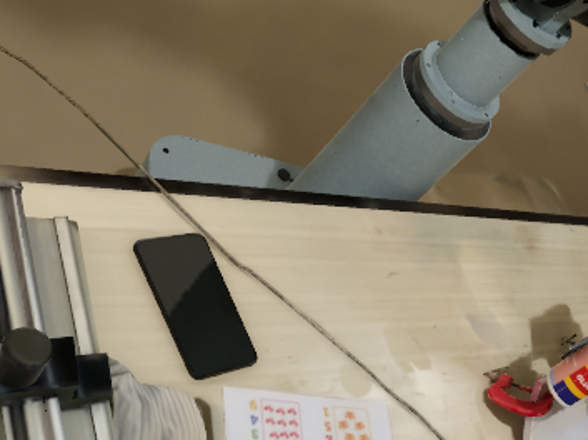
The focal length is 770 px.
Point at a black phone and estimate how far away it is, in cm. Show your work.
Pixel: (195, 270)
Endpoints: (165, 236), (227, 372)
Span in pixels = sqrt((227 - 165)^2 + (372 - 236)^2) = 149 px
Physical span: about 17.0 cm
Depth = focal length * physical span / span in pixels = 770 * 17.0 / 149 = 87.9 cm
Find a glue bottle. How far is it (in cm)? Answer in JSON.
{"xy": [573, 392], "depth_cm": 91.8}
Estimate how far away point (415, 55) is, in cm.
112.2
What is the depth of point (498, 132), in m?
2.765
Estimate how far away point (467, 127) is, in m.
1.074
